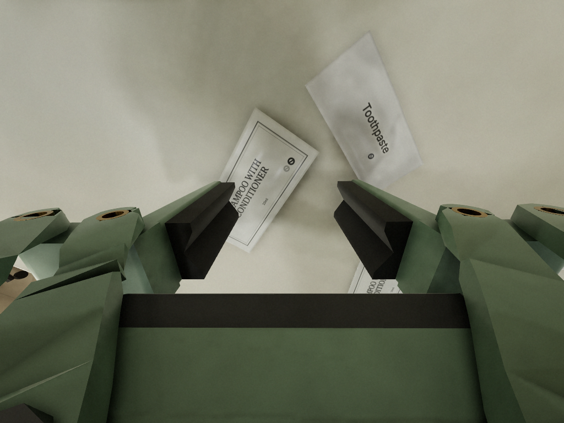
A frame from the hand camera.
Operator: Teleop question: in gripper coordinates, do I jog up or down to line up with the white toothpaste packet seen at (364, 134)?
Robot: Up.
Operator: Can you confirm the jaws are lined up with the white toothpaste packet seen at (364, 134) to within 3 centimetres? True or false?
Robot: False.
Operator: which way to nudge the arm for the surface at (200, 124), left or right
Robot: Left.
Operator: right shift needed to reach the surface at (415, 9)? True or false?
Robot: True.
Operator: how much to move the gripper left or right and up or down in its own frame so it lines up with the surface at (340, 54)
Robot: 29 millimetres right and 74 millimetres up.
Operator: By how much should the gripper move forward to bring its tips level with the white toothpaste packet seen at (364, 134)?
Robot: 18 millimetres.
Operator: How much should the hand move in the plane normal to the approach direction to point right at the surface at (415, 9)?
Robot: 64 millimetres right and 91 millimetres up.
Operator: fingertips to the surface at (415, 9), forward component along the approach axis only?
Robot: 21 millimetres.
